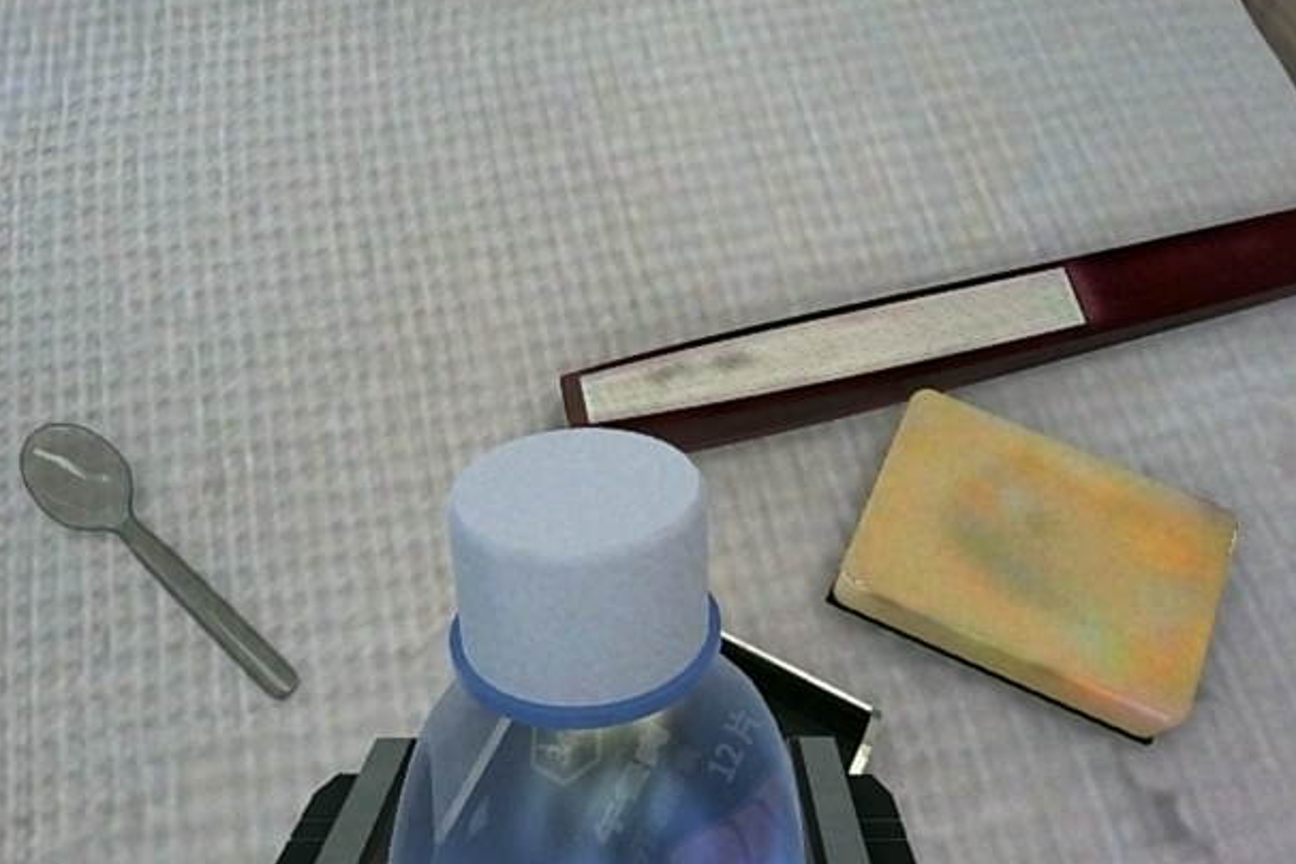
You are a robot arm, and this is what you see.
Determine the physical width of the yellow sponge at (x=1023, y=540).
In reality, the yellow sponge at (x=1023, y=540) is 10.8 cm wide.
What's the camera depth reading for the yellow sponge at (x=1023, y=540)?
The distance from the camera to the yellow sponge at (x=1023, y=540) is 34.1 cm.
Please compute the straight-line distance between the yellow sponge at (x=1023, y=540) and the dark red bar at (x=685, y=411).
The yellow sponge at (x=1023, y=540) and the dark red bar at (x=685, y=411) sit about 11.4 cm from each other.
